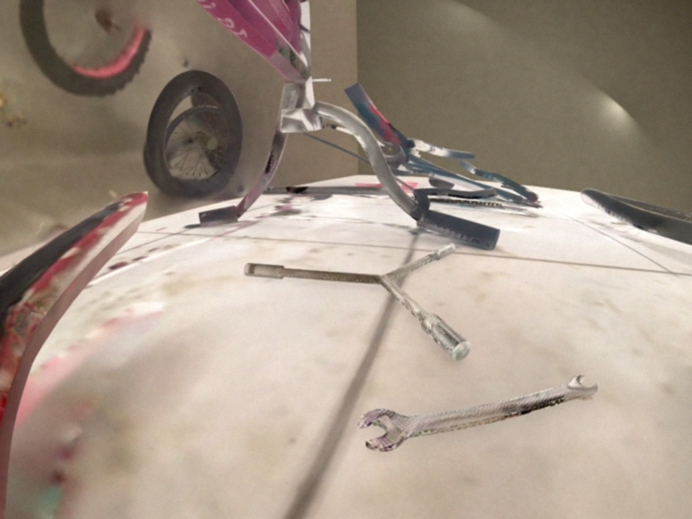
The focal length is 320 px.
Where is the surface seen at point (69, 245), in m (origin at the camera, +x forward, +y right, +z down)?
(0.124, -0.148, -0.007)

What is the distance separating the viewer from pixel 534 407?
128 millimetres

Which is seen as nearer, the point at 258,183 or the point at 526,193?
the point at 258,183

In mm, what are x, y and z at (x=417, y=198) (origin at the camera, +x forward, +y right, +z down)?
(483, 113, -96)

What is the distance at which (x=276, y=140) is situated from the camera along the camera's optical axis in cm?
46.2

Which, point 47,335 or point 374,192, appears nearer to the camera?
point 47,335

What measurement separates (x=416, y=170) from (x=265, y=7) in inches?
23.12

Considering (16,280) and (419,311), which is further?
(419,311)

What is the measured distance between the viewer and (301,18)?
0.365 meters

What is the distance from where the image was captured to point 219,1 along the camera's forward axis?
0.682 ft

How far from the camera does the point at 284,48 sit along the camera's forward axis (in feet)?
1.114

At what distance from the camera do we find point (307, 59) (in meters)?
0.415

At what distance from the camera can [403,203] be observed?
487 millimetres

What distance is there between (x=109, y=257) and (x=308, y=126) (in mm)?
343

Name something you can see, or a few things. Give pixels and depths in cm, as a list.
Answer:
- pink bicycle (286,48): 34.2 cm
- silver wrench (424,424): 12.8 cm
- bicycle wheel (638,210): 50.5 cm

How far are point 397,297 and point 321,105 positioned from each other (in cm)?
31.5

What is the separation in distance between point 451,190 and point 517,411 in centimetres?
37.5

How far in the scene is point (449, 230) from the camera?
44.6 centimetres
